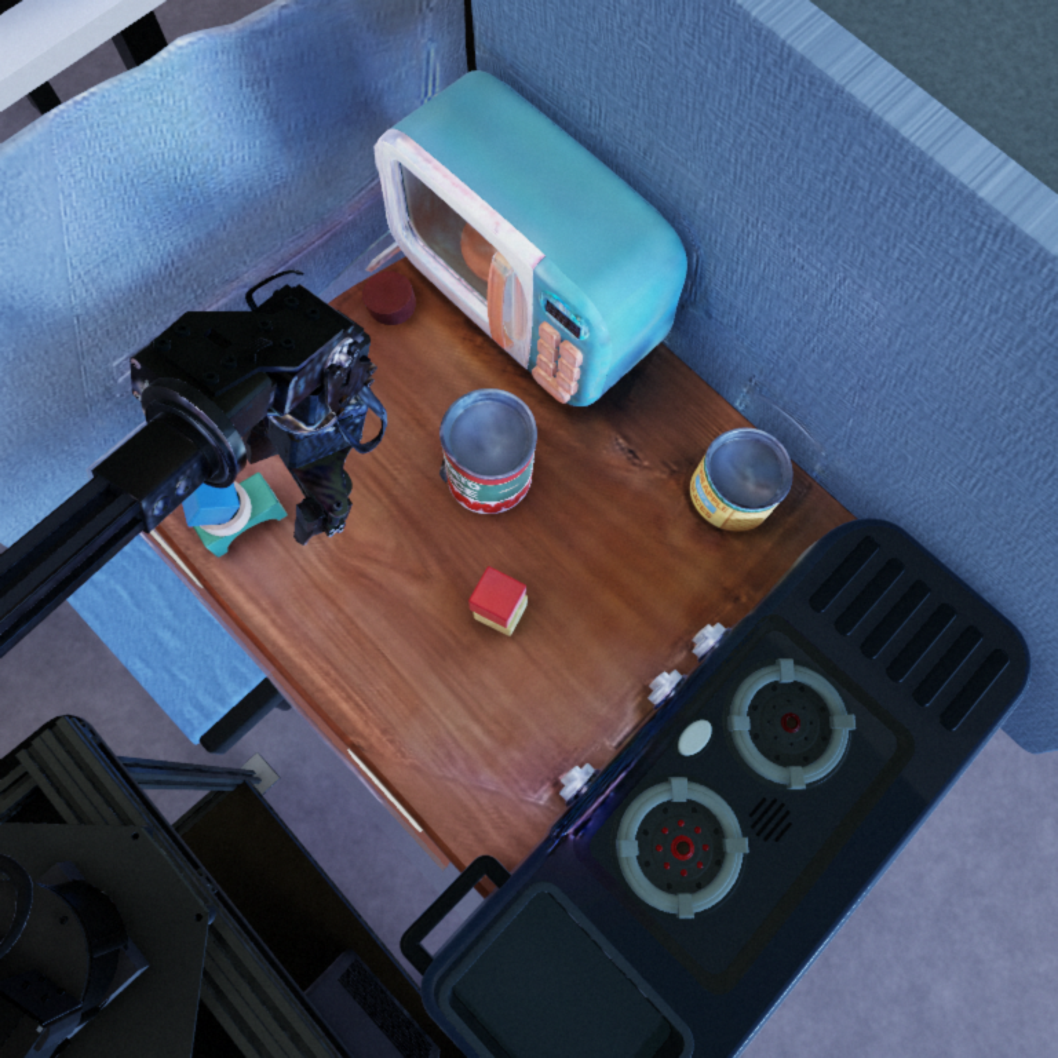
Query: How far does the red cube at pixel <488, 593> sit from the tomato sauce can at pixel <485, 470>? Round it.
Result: Approximately 3 inches
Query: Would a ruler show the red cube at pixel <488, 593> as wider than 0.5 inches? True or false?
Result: True
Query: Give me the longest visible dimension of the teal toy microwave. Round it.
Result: Approximately 9 inches
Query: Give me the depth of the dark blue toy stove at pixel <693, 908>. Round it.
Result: Approximately 23 inches
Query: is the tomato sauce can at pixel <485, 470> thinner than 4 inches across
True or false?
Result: True
